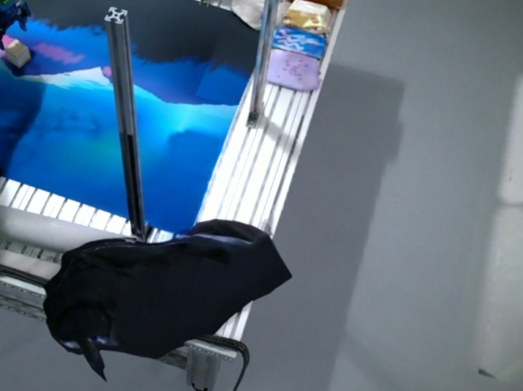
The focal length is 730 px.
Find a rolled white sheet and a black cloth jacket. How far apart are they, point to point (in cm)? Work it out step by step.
Rolled white sheet: at (38, 233), depth ≈ 187.5 cm
Black cloth jacket: at (240, 266), depth ≈ 181.5 cm
Gap across the image ≈ 51.8 cm
Depth gap = 187.5 - 181.5 = 6.0 cm
Total distance = √(gap across the image² + depth gap²) = √(51.8² + 6.0²) = 52.1 cm
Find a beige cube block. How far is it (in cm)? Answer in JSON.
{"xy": [16, 50], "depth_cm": 215.4}
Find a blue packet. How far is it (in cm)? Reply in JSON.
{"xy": [293, 44], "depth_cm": 218.8}
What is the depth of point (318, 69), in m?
2.185
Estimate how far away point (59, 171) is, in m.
2.020
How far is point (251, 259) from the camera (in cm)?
182.8
